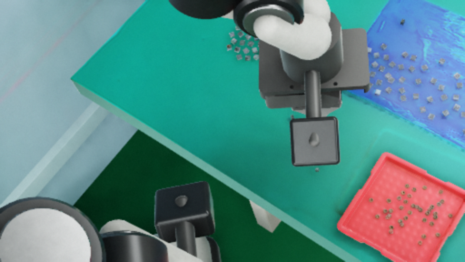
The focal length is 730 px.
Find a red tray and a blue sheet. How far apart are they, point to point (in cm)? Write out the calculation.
Red tray: pixel (390, 176), depth ≈ 76.1 cm
Blue sheet: pixel (436, 38), depth ≈ 83.6 cm
Gap across the image ≈ 16.7 cm
Depth gap = 83.6 − 76.1 = 7.5 cm
Total distance = √(gap across the image² + depth gap²) = √(16.7² + 7.5²) = 18.3 cm
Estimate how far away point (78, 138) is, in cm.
153.0
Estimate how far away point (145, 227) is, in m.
1.612
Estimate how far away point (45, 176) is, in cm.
150.0
